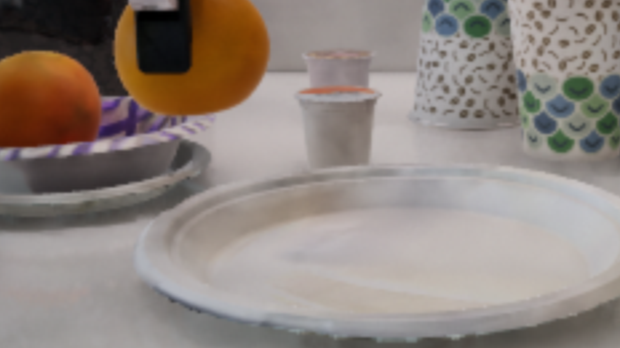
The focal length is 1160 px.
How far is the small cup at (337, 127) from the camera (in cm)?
65.4
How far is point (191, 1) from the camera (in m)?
0.47
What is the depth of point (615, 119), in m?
0.68
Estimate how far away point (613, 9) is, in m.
0.65
